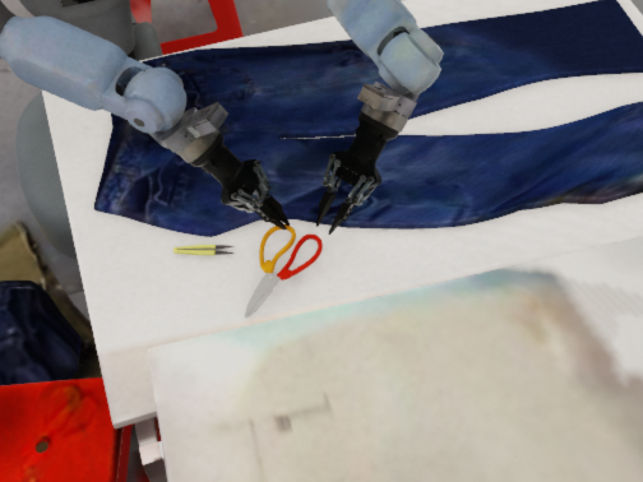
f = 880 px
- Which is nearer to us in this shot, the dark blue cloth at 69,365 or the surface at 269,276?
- the surface at 269,276
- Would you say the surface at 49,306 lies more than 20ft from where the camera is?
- no
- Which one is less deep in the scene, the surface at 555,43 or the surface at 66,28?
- the surface at 66,28
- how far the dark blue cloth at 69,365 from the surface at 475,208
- 3.6ft
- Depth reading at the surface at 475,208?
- 5.1ft
